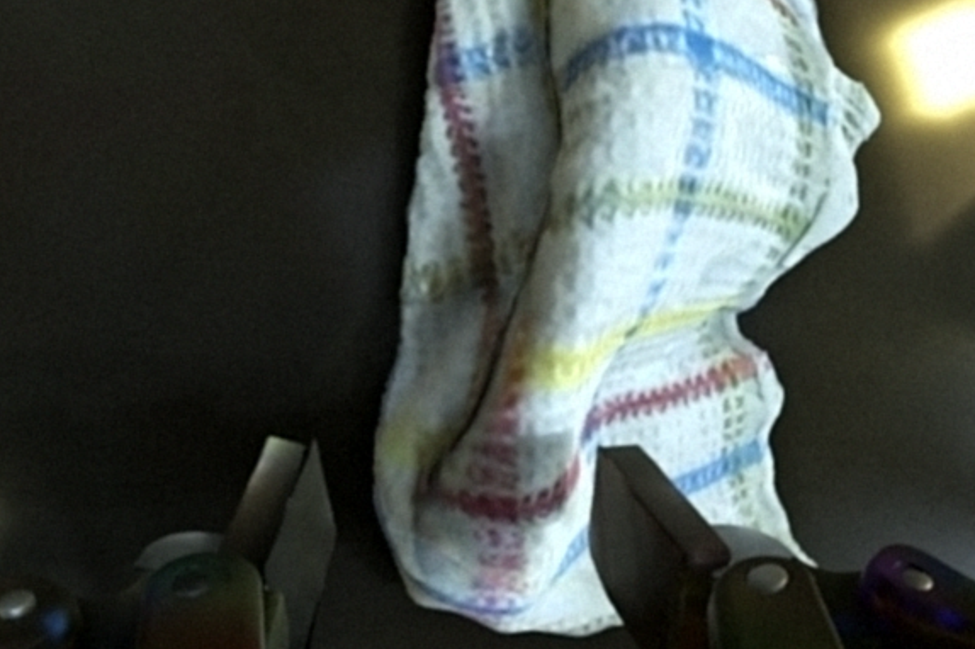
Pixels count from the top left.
**Looking at this frame, how far are the fingertips from the white checkered cloth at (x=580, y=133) (inches)? Tell me briefly.**
Close to 2.6 inches.

**Looking at this frame, how far are the fingertips from the point at (x=882, y=237) (inches)? Tell me briefly.**
Close to 6.9 inches.

